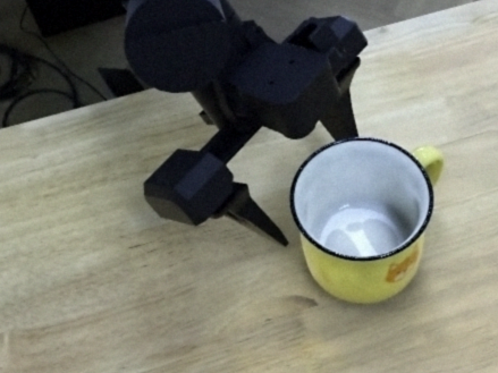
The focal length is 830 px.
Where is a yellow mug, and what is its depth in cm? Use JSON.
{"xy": [344, 193], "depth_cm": 63.2}
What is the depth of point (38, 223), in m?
0.665
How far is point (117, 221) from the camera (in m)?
0.661
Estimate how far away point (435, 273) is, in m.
0.615
